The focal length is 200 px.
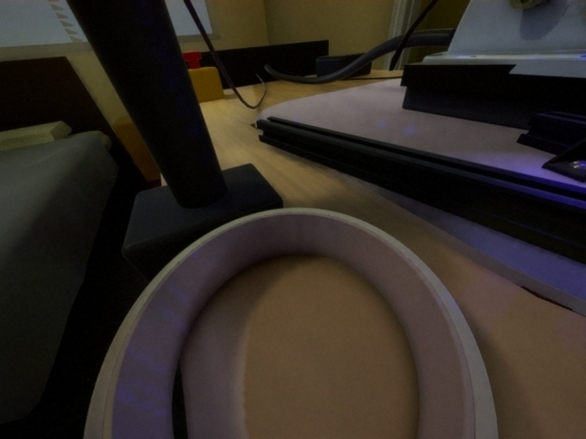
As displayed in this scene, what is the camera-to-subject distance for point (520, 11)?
155 mm

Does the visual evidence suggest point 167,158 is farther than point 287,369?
Yes

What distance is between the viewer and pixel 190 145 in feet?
0.29

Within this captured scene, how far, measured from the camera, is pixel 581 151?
0.392 feet

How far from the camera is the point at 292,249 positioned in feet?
0.31

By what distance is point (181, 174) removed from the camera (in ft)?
0.31

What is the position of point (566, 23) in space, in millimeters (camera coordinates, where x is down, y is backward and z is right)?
(-137, -138, 190)

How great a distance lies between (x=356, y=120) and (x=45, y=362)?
3.174ft

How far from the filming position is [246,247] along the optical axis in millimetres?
86

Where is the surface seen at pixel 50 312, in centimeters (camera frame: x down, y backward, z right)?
(29.2, -62.2, -75.7)

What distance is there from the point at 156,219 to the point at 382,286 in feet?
0.36

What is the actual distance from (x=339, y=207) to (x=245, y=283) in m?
0.07

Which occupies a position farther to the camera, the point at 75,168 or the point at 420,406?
the point at 75,168

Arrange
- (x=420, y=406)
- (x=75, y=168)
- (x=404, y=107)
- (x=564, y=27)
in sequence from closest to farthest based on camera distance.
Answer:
(x=420, y=406), (x=564, y=27), (x=404, y=107), (x=75, y=168)

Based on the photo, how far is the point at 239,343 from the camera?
69mm

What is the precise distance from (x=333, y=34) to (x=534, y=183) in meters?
1.82

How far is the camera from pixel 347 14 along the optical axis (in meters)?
1.24

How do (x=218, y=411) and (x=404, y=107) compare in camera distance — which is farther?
(x=404, y=107)

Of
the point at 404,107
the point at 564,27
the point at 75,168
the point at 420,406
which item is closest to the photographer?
the point at 420,406

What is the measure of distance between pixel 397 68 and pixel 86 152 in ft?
6.24

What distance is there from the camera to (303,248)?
0.09 m

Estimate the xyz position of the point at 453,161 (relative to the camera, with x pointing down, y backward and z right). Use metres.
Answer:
(-0.029, -0.099, 0.080)

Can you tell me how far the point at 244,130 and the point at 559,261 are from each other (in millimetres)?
280
